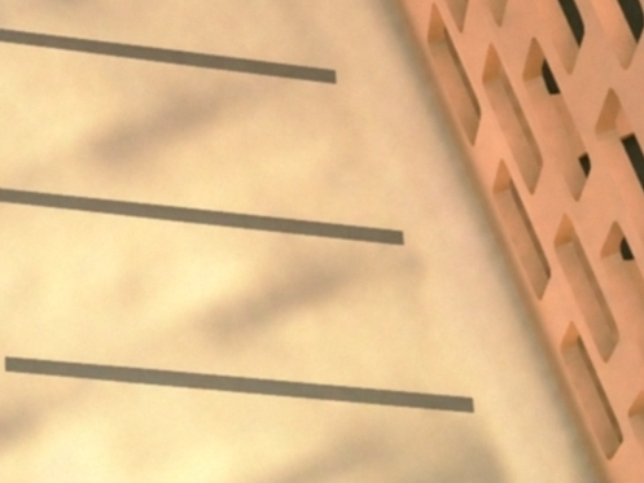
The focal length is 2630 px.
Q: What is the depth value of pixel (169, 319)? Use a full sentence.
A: The scene depth at pixel (169, 319) is 30.4cm.
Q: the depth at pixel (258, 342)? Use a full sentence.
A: Looking through the camera, pixel (258, 342) is about 30.7cm away.
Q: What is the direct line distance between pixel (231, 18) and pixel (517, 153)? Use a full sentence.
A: In the real scene, pixel (231, 18) and pixel (517, 153) are separated by 4.5cm, point to point.
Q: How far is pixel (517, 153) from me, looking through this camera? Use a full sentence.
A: The distance between the lens and pixel (517, 153) is 29.8cm.
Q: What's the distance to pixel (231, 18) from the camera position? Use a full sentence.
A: The distance between the camera and pixel (231, 18) comes out to 32.3cm.
